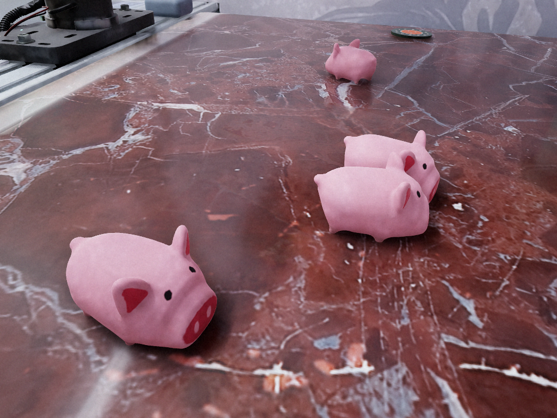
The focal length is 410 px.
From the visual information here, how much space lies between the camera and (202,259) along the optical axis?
15.7cm

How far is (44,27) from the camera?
1.338 feet

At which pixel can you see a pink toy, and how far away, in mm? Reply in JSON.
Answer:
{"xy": [359, 189], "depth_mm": 162}

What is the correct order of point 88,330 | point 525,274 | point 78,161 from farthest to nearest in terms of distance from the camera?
point 78,161 > point 525,274 > point 88,330

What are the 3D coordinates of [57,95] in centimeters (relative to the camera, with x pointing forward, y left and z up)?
(29.9, 16.1, 8.3)

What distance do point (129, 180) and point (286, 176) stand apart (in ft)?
0.259

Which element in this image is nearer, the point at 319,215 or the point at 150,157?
the point at 319,215

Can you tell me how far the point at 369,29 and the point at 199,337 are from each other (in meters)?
0.541

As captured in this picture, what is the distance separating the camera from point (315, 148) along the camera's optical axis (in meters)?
0.243

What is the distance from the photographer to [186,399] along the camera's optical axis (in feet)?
0.363

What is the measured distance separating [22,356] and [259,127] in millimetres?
187

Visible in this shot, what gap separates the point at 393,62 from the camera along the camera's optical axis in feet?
1.366

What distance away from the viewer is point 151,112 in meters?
0.279

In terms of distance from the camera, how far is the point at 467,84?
0.365 m

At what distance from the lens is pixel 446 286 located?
151 millimetres

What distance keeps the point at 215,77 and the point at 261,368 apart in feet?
0.938

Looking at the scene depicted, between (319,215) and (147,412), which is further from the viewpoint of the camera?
(319,215)

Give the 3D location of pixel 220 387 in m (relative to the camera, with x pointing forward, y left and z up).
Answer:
(0.114, 0.016, -0.050)
